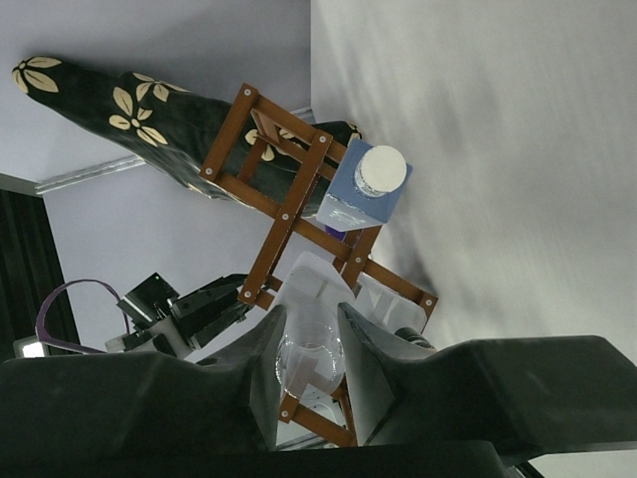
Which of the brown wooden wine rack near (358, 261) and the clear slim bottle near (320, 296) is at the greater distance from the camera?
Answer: The brown wooden wine rack lies farther out.
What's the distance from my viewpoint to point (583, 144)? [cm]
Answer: Somewhere near 11.8 cm.
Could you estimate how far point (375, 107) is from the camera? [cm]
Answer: Point (375, 107) sits about 33.3 cm away.
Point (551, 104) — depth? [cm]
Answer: Roughly 12.6 cm from the viewpoint.
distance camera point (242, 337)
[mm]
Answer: 93 mm or so.
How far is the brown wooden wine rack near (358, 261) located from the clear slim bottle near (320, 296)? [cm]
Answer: Estimated: 16.1 cm.
